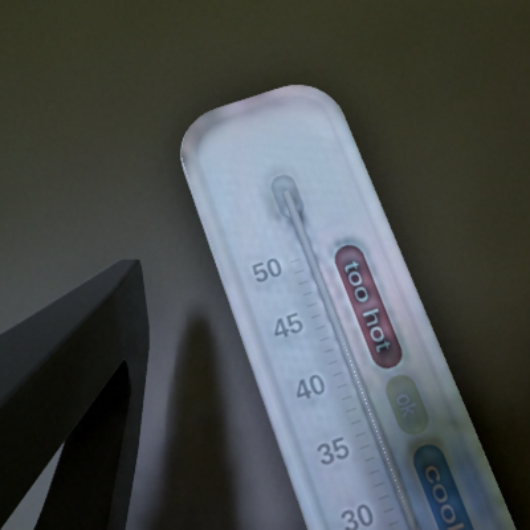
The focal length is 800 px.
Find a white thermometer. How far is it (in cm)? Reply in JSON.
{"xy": [253, 174], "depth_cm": 13.7}
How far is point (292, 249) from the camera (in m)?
0.133
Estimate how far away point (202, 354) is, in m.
0.138
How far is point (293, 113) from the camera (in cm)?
14.0
